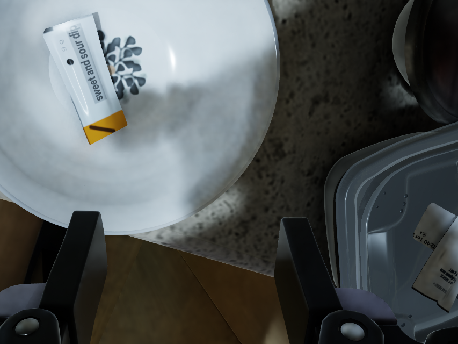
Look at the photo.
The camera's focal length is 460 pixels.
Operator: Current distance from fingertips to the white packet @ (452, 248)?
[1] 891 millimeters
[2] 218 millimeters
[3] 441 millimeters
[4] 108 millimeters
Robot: [2] 218 millimeters
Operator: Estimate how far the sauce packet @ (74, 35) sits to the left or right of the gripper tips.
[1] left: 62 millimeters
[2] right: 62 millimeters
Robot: [1] left: 62 millimeters
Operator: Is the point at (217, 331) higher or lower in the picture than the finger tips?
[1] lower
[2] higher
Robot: [1] lower
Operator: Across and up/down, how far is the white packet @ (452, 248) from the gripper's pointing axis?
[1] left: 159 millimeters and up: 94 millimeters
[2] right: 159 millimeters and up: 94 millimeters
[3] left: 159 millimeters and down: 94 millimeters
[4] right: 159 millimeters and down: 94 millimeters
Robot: [4] right: 159 millimeters and down: 94 millimeters
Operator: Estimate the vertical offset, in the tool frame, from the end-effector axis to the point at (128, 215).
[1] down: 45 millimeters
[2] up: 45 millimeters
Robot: [1] down: 45 millimeters
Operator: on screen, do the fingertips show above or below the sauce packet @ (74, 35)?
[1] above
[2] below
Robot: [2] below
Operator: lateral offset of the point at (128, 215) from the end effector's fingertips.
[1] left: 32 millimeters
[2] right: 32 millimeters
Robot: [1] left: 32 millimeters
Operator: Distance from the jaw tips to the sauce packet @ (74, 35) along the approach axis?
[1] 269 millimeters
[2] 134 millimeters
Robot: [2] 134 millimeters
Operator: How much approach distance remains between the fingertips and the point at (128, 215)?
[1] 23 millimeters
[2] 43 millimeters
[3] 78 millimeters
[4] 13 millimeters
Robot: [3] 78 millimeters
